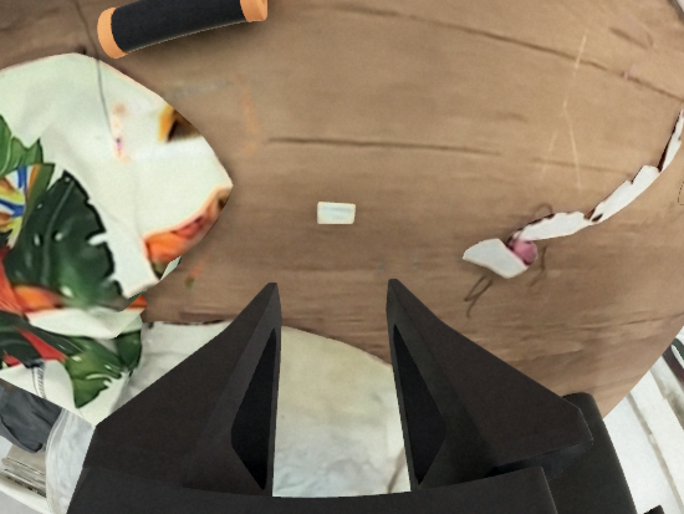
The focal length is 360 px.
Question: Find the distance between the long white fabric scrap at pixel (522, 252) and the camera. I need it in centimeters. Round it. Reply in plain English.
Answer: The estimated depth of the long white fabric scrap at pixel (522, 252) from the camera is 17 cm.

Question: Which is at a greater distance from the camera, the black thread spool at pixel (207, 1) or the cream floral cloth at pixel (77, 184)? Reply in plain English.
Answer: Between the black thread spool at pixel (207, 1) and the cream floral cloth at pixel (77, 184), the more distant from the lens is the cream floral cloth.

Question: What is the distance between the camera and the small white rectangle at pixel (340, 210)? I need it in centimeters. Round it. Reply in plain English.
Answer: The range from the camera to the small white rectangle at pixel (340, 210) is 15 cm.

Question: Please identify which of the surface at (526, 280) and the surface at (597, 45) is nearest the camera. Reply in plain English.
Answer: Checking the surface at (526, 280) against the surface at (597, 45), the one with less depth is the surface at (597, 45).

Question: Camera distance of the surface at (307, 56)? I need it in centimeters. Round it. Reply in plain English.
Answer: Along the camera's viewing axis, the surface at (307, 56) is 11 cm out.

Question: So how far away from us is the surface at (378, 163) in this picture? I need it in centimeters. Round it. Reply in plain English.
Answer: In this image, the depth of the surface at (378, 163) is roughly 14 cm.

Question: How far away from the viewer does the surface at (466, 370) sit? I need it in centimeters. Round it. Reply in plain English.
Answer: Seen from the camera, the surface at (466, 370) lies at a depth of 6 cm.

